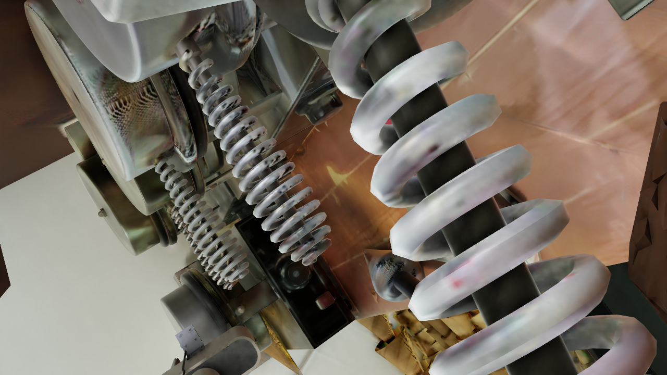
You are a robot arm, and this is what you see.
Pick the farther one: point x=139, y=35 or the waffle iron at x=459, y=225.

point x=139, y=35

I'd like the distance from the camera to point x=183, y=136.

550 mm

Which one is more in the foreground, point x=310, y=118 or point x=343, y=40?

point x=343, y=40

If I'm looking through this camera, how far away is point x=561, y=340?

80 mm

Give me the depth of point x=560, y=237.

555 mm

